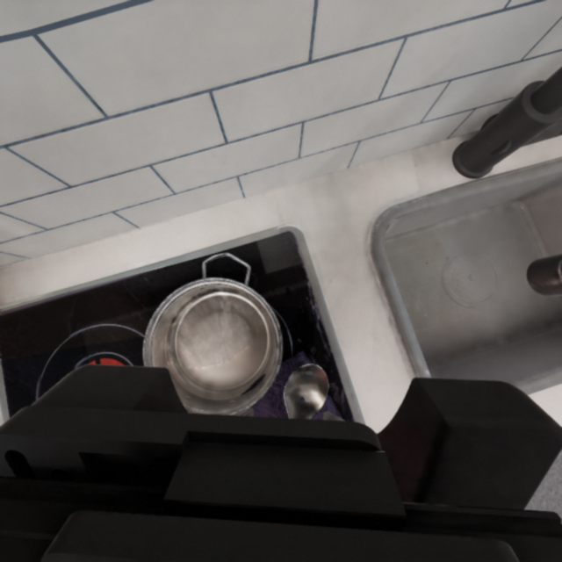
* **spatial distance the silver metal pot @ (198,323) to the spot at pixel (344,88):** 7.5 in
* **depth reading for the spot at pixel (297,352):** 8.2 in
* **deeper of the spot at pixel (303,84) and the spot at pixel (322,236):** the spot at pixel (322,236)
